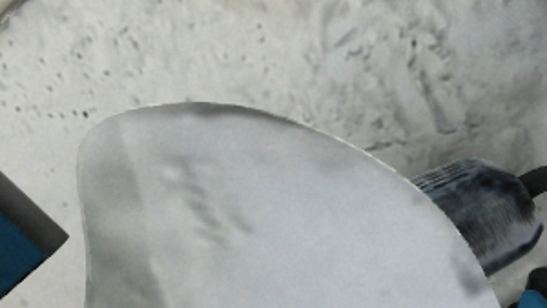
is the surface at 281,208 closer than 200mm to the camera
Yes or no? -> Yes
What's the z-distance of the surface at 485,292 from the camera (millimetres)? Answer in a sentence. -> That's 114mm.
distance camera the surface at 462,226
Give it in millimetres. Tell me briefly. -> Around 187mm.
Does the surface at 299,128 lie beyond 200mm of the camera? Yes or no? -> No
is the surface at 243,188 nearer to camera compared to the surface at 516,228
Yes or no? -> Yes
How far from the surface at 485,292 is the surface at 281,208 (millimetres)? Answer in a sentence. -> They're about 62mm apart.
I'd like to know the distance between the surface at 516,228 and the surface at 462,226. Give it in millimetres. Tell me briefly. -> Somewhere around 26mm.
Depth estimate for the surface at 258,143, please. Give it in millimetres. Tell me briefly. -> 116mm or so.
